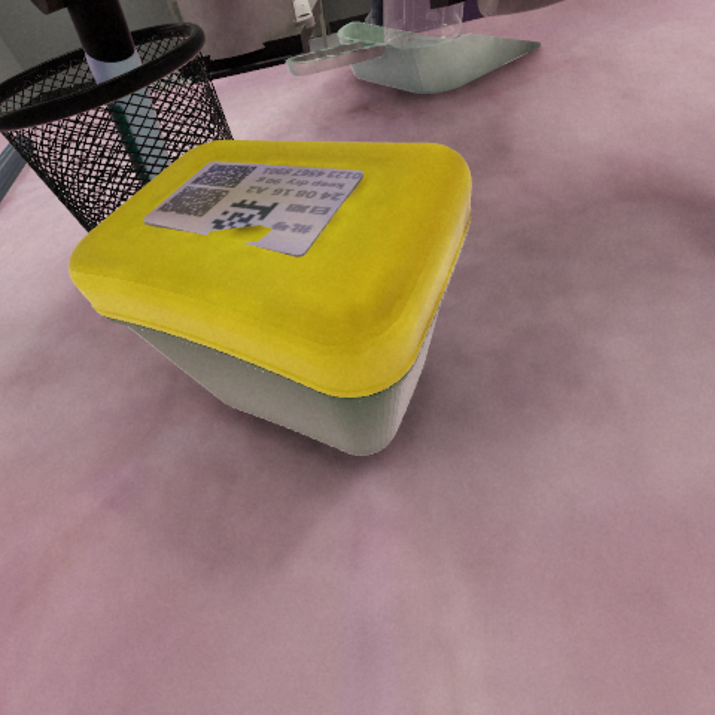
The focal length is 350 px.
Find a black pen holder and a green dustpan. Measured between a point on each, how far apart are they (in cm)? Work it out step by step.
Black pen holder: pixel (130, 78), depth: about 10.7 cm
Green dustpan: pixel (461, 63), depth: about 27.0 cm
Offset across the image: about 21.7 cm
Depth offset = 27.0 - 10.7 = 16.3 cm
Distance = sqrt(offset across the image^2 + depth offset^2) = sqrt(21.7^2 + 16.3^2) = 27.1 cm
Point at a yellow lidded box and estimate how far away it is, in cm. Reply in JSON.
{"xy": [280, 399], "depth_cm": 9.3}
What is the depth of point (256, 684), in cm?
9.1
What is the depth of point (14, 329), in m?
0.20
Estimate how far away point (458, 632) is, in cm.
9.0
